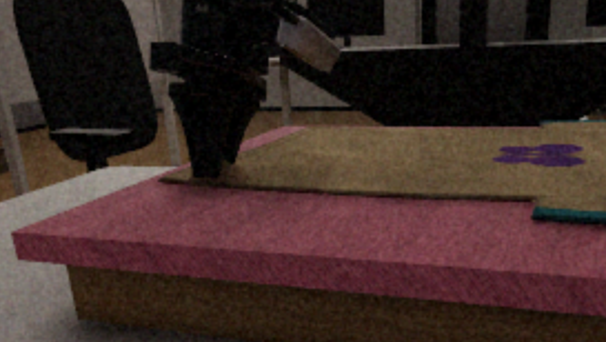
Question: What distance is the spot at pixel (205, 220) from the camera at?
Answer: 41.1 cm

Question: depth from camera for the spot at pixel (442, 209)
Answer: 40.1 cm

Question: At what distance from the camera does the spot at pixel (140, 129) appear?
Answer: 224.5 cm

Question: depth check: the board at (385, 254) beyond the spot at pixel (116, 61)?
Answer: no

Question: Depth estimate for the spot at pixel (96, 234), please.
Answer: 39.7 cm

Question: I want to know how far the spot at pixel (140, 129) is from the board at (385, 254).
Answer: 202.4 cm

